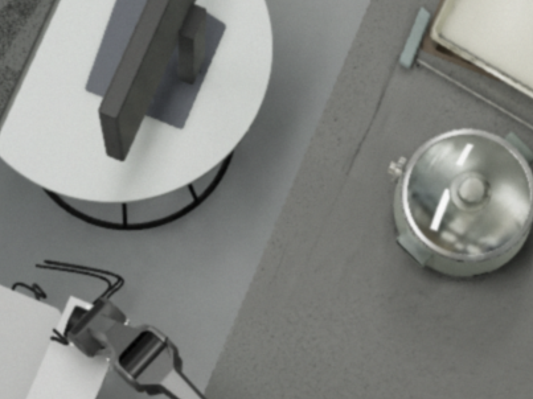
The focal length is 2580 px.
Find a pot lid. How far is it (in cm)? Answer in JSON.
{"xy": [475, 219], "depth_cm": 443.9}
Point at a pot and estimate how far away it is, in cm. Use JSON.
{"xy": [471, 268], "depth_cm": 449.6}
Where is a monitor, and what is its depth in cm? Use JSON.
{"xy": [138, 57], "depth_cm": 419.4}
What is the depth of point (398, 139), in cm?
463.7
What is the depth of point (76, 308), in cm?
459.7
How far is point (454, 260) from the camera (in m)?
4.46
